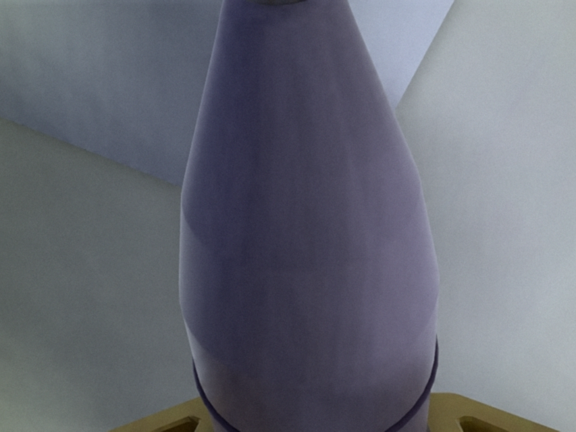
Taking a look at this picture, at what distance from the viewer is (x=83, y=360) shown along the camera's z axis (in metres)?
0.169

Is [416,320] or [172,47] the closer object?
[416,320]

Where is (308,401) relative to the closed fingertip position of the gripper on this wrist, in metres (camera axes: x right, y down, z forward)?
(-0.004, -0.013, -0.042)

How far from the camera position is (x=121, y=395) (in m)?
0.174

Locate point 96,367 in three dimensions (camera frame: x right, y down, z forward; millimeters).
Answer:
(-44, 35, 170)

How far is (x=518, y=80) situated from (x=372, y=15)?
0.035 m

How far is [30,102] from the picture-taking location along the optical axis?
0.144 meters

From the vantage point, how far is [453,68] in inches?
5.90

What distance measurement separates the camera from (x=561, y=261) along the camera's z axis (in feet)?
0.553

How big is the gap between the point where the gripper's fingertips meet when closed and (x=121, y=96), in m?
0.079

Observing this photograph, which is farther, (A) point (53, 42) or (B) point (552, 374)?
(B) point (552, 374)

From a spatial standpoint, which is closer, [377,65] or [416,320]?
[416,320]

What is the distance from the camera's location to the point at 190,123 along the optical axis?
0.482 feet

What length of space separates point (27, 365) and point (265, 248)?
0.456 ft

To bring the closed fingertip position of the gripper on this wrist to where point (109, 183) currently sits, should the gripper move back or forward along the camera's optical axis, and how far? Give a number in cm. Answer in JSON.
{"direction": "forward", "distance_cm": 5.8}

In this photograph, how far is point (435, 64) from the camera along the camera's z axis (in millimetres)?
149

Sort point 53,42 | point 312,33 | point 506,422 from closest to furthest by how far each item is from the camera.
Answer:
point 312,33 < point 506,422 < point 53,42

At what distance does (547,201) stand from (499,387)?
0.161 feet

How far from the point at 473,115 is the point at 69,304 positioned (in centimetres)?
9.7

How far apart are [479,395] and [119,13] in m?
0.122

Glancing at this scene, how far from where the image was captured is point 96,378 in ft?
0.562

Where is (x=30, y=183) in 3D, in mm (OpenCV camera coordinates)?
(-53, -7, 153)

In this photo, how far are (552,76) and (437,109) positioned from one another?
25 mm

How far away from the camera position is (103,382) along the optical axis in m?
0.172

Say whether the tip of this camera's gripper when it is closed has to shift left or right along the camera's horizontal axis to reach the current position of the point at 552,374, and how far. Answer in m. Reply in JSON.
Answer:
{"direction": "right", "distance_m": 0.060}

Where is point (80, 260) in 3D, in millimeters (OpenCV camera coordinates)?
(-45, 10, 160)

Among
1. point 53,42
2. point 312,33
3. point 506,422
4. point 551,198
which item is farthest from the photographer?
point 551,198
